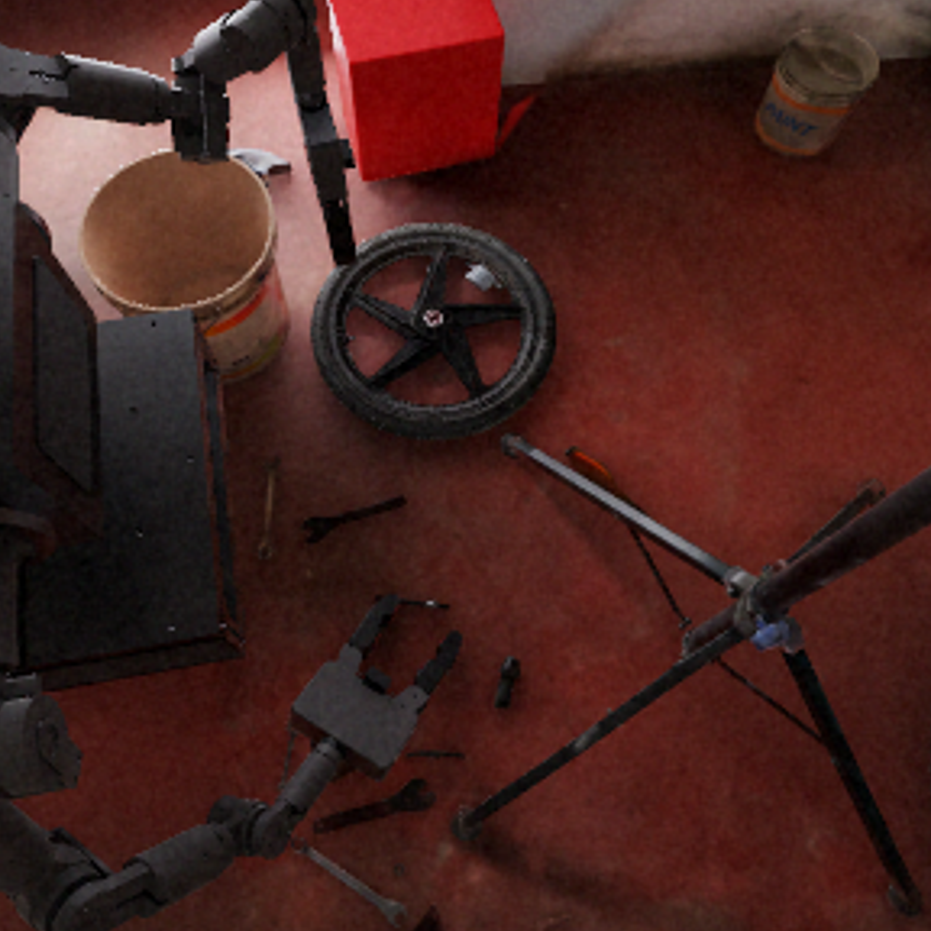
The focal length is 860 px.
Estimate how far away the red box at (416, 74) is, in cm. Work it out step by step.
True size ≈ 32.7 cm
Opposite edges: (340, 84), (503, 63)
Apparent size = √((503 − 340)² + (84 − 63)²) = 164 px
Depth = focal length × true size / apparent size = 860 × 32.7 / 164 = 171.5 cm
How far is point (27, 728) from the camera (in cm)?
76.1
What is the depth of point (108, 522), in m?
1.196
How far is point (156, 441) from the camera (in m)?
1.242
